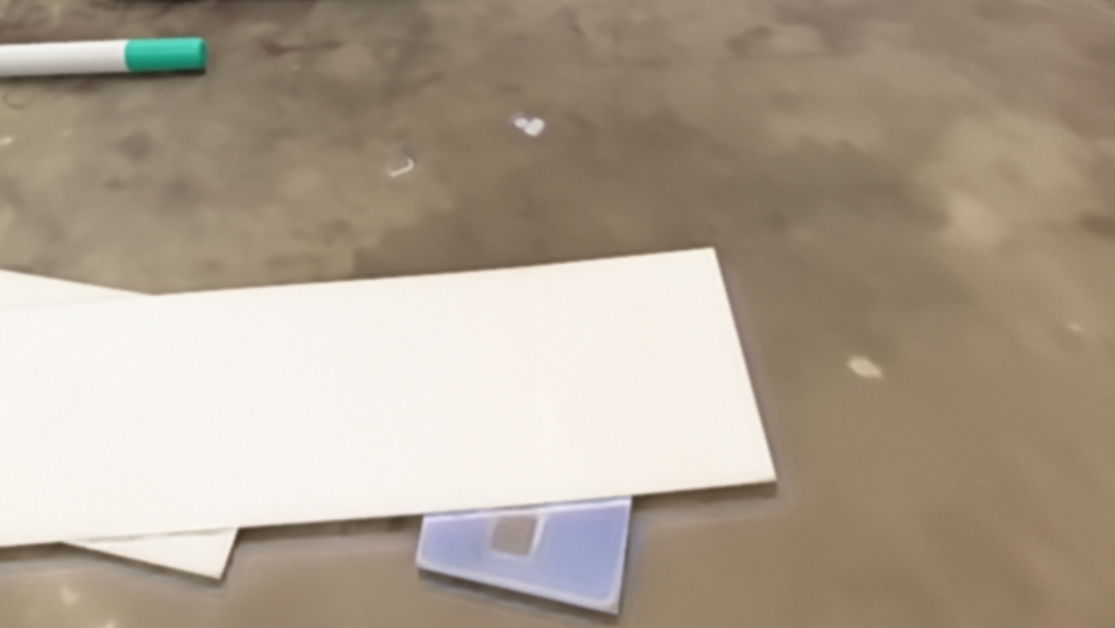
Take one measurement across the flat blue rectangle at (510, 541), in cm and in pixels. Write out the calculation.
Real span ≈ 5.4 cm
Opposite edges: (421, 531), (624, 555)
Span in the image = √((624 − 421)² + (555 − 531)²) = 204 px
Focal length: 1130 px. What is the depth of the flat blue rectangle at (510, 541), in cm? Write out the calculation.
Distance from the camera = focal length × real span ÷ span in the image = 1130 × 5.4 ÷ 204 = 29.9 cm
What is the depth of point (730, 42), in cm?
45.4
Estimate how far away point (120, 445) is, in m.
0.331
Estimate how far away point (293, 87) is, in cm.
45.7
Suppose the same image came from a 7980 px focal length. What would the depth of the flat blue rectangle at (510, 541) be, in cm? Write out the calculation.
Distance from the camera = focal length × real span ÷ span in the image = 7980 × 5.4 ÷ 204 = 211.2 cm
